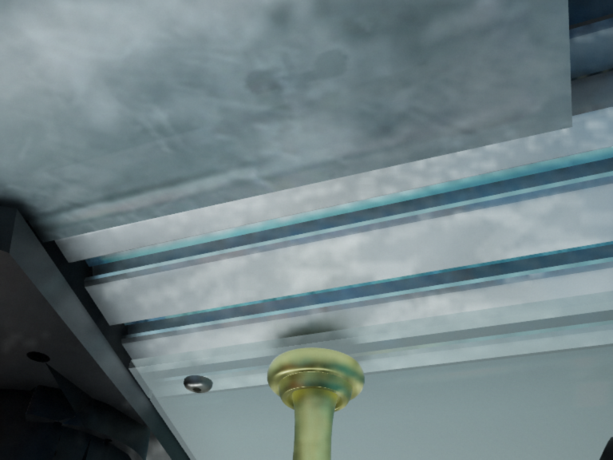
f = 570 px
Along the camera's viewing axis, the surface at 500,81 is 9 cm out.
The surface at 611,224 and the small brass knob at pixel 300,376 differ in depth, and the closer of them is the surface at 611,224.
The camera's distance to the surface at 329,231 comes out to 13 cm.
